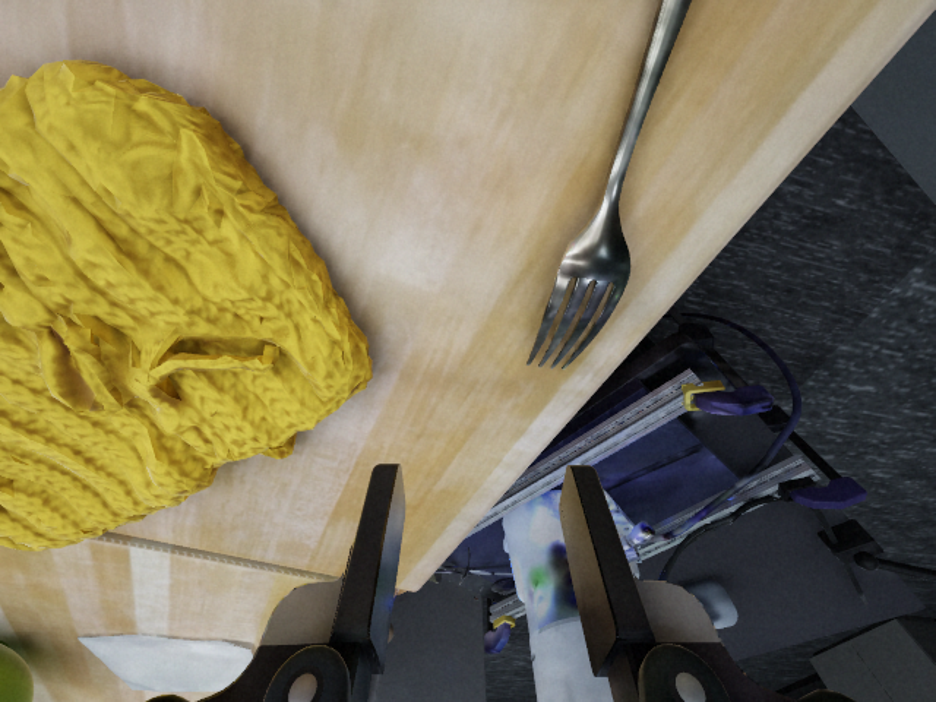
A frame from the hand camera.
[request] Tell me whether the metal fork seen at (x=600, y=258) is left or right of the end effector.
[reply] Right.
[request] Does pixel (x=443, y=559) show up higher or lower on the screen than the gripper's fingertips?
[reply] Lower.
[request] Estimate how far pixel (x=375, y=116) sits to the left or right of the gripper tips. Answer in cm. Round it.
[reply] 3 cm to the left.
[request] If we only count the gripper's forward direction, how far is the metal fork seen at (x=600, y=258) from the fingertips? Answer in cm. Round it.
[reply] Roughly 6 cm.
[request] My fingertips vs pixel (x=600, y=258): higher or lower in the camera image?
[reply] Lower.
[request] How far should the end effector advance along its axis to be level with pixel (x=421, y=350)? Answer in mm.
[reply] Roughly 79 mm.
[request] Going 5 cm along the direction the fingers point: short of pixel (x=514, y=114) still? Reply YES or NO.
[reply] YES.
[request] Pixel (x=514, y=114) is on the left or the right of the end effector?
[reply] Right.
